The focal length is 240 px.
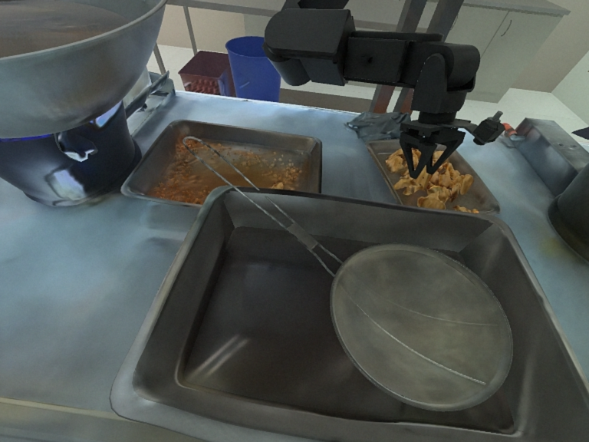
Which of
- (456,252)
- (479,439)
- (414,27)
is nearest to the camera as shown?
(479,439)

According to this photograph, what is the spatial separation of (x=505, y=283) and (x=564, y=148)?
1.737ft

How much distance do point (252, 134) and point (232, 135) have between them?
5.4 cm

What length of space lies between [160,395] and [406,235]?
437 mm

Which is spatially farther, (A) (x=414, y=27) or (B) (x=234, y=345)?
(A) (x=414, y=27)

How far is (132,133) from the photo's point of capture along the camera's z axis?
644 millimetres

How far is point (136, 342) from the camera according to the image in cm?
26.4

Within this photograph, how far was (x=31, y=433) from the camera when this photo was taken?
0.237 meters

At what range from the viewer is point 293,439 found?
23.2 centimetres

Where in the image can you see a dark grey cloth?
(383,126)

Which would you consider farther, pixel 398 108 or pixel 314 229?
pixel 398 108

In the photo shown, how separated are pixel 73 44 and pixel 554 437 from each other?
68.2 centimetres

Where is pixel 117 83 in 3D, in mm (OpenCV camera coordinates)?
(-250, -195, 337)

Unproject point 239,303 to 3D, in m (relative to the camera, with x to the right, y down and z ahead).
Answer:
(-0.090, 0.136, 0.392)

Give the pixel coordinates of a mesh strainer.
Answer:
(447, 332)

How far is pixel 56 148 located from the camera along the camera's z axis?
40.2 cm

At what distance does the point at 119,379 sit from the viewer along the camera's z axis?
0.801ft

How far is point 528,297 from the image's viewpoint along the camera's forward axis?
1.126 feet

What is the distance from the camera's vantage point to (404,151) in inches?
17.83
